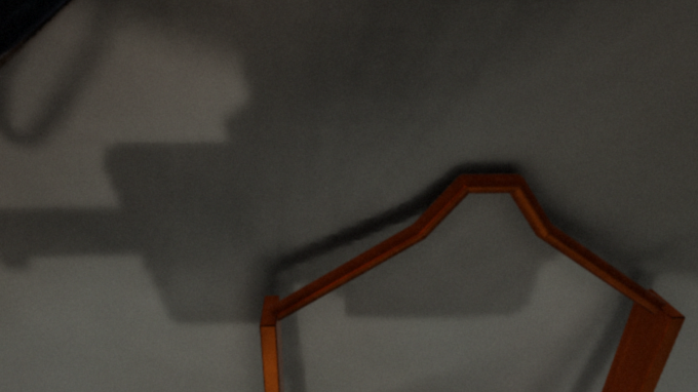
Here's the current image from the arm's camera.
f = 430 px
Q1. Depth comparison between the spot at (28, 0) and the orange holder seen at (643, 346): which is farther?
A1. the spot at (28, 0)

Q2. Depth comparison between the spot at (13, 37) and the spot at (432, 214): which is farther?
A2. the spot at (13, 37)

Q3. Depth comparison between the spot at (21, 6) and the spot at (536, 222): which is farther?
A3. the spot at (21, 6)

